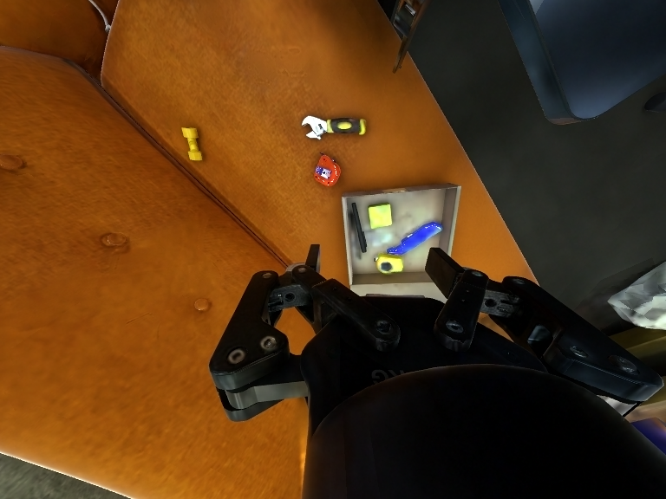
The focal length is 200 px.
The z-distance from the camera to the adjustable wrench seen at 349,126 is 40.1 cm.
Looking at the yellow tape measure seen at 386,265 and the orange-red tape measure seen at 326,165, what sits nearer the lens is the orange-red tape measure.
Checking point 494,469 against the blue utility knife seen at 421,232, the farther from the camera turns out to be the blue utility knife seen at 421,232.
